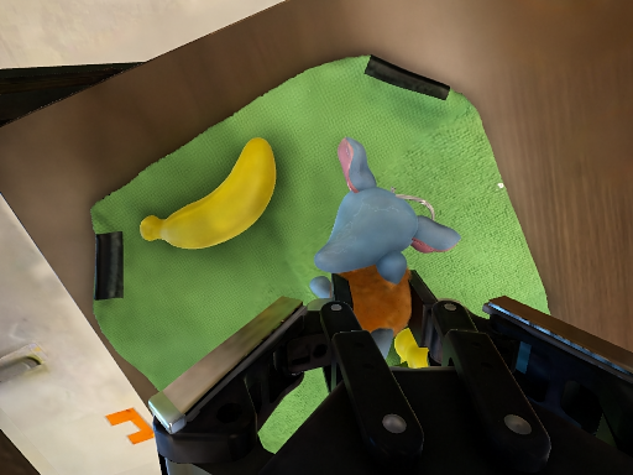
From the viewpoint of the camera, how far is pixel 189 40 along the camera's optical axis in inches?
31.58

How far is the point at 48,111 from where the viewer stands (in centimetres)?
19.7

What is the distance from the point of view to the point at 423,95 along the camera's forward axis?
186 mm

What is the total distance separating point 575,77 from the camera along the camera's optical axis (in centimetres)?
19.4

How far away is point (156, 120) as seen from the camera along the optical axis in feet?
0.654

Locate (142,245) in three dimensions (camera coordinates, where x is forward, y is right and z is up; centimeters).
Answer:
(22.0, -11.9, -0.5)

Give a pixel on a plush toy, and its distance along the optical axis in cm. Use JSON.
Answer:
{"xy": [362, 251], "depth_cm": 13.6}

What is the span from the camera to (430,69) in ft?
0.629

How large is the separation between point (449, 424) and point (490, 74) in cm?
19.8

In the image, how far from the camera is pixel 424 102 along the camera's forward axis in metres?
0.188

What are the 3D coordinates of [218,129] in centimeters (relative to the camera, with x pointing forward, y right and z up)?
(19.7, -6.0, 6.6)

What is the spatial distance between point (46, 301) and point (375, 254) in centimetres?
126.0

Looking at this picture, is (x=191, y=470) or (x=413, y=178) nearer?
(x=191, y=470)

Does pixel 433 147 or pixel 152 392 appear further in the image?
pixel 152 392

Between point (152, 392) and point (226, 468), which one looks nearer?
point (226, 468)

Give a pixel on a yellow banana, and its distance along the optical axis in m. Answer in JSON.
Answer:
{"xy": [241, 205], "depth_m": 0.182}

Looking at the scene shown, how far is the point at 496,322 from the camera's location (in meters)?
0.114

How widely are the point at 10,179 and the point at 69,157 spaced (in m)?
0.044

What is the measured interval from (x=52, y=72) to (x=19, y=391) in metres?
1.407
